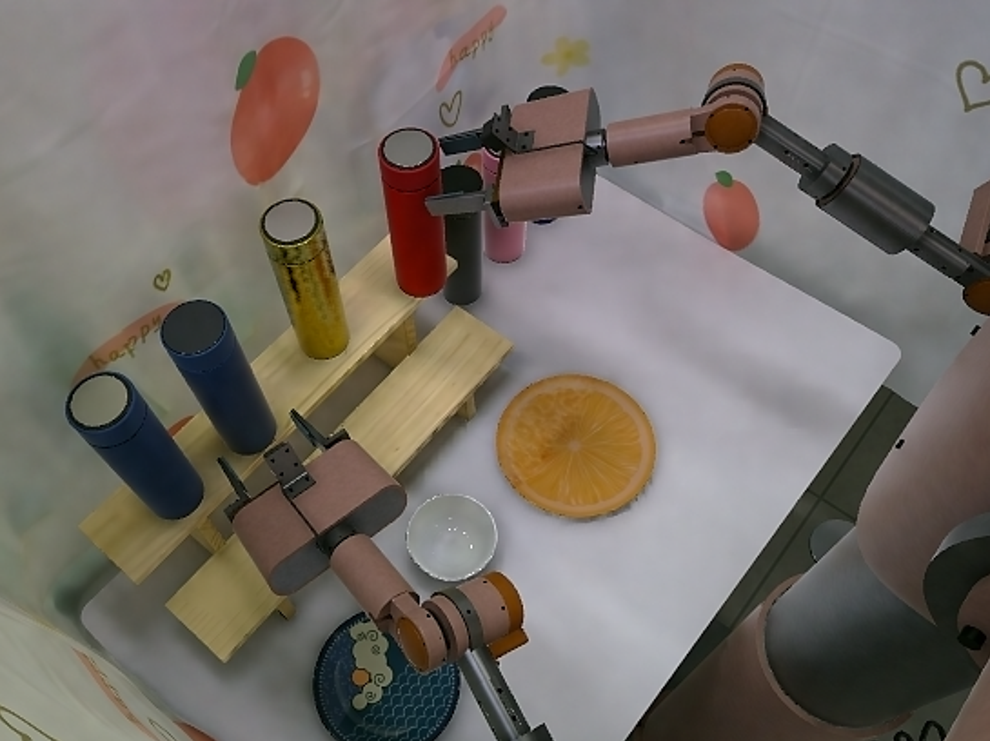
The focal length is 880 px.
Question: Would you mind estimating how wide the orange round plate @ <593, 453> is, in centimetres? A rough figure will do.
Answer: about 21 centimeters

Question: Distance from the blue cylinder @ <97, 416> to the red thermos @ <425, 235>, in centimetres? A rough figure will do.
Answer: about 41 centimeters

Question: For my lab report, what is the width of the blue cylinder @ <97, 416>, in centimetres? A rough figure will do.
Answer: about 7 centimeters

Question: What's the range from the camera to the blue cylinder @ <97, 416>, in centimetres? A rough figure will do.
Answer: about 77 centimeters

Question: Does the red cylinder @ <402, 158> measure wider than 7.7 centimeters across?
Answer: nope

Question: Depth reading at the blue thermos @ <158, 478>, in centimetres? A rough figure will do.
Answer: about 87 centimeters

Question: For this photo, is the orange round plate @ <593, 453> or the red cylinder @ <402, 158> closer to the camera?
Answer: the red cylinder

